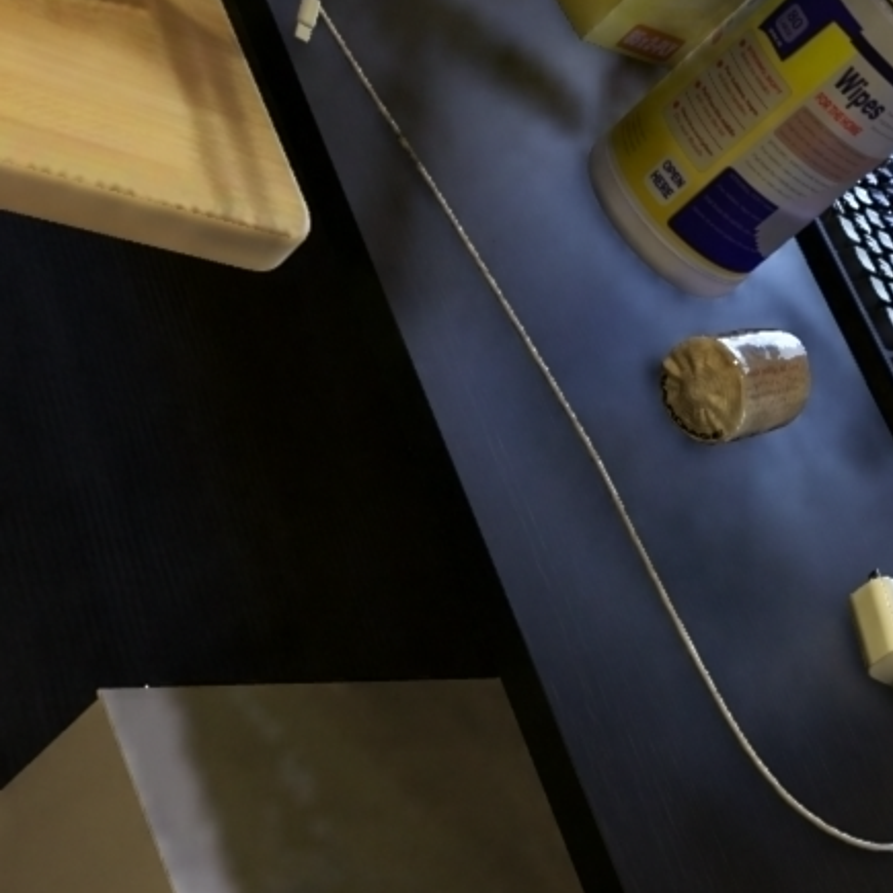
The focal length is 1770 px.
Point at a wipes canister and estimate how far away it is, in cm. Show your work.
Position in the image: (824, 122)
Edge pixels: (729, 16), (867, 174)
Span in the image = √((867 - 729)² + (174 - 16)²) = 210 px
Real span ≈ 10.4 cm
Depth = focal length · real span / span in the image = 1770 · 10.4 / 210 = 87.7 cm
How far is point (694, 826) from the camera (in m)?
0.654
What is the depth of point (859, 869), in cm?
72.0
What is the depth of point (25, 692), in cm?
140.4
